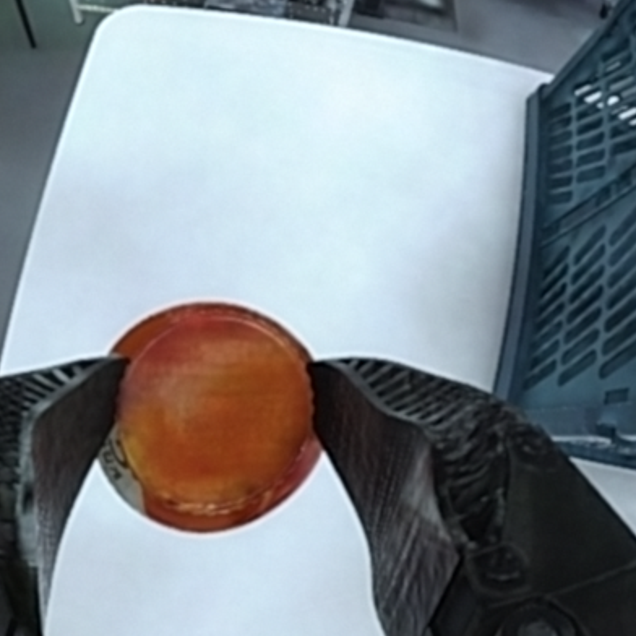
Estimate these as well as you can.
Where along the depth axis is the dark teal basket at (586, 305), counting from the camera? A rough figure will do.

41 centimetres.

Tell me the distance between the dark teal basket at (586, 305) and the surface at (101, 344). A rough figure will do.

37 centimetres.

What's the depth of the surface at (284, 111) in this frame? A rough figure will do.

40 centimetres.

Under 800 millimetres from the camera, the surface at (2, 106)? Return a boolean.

False

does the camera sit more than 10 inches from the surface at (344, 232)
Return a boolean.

True

